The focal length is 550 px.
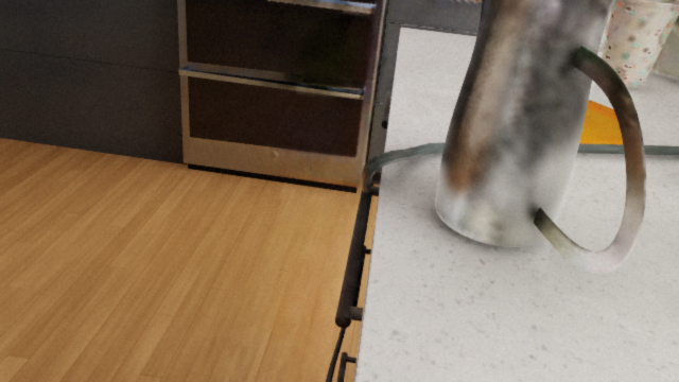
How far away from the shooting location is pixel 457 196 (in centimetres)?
35.5

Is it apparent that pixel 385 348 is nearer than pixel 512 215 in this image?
Yes

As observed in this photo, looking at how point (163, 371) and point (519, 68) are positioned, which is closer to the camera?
point (519, 68)

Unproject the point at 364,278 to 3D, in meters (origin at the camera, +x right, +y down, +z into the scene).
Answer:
(0.082, 0.290, 1.835)

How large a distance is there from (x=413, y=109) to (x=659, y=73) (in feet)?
1.599

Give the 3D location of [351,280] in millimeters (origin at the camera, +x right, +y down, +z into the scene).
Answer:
(10, 72, 442)

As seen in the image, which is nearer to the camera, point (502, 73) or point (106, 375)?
point (502, 73)

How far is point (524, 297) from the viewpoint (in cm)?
31.3

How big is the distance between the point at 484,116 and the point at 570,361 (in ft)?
0.467

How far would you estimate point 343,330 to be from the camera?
1.051m

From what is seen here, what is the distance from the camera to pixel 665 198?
1.473 ft

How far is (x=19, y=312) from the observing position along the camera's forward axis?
153.9 cm

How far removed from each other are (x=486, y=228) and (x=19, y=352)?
4.756 feet

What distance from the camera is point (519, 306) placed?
12.04 inches

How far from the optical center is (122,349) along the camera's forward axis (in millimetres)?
1456

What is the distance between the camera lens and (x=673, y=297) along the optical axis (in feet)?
1.075

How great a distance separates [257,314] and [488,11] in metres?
1.424

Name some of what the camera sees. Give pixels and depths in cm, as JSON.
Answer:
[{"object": "metal drinkware container", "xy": [536, 84], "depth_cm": 30.9}, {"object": "drawer", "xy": [354, 250], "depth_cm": 48.0}]
